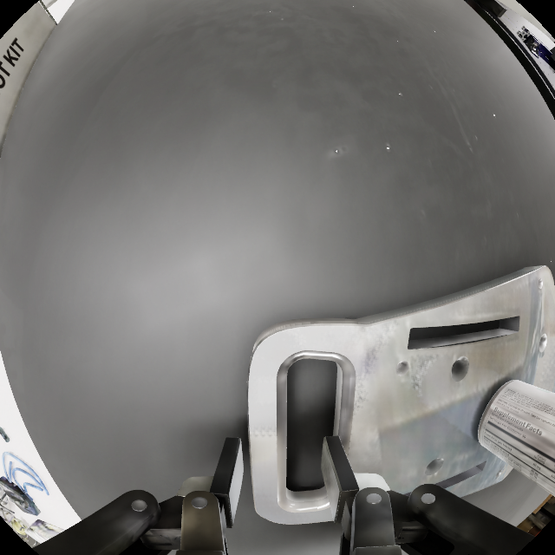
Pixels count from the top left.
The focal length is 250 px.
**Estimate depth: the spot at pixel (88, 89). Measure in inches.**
The estimated depth of the spot at pixel (88, 89) from the camera is 4.9 inches.

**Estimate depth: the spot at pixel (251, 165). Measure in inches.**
The estimated depth of the spot at pixel (251, 165) from the camera is 4.9 inches.

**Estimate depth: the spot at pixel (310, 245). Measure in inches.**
The estimated depth of the spot at pixel (310, 245) from the camera is 4.9 inches.

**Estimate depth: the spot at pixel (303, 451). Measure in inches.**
The estimated depth of the spot at pixel (303, 451) from the camera is 4.8 inches.

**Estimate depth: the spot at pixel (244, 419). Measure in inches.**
The estimated depth of the spot at pixel (244, 419) from the camera is 4.8 inches.

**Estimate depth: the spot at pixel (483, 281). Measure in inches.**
The estimated depth of the spot at pixel (483, 281) from the camera is 5.0 inches.

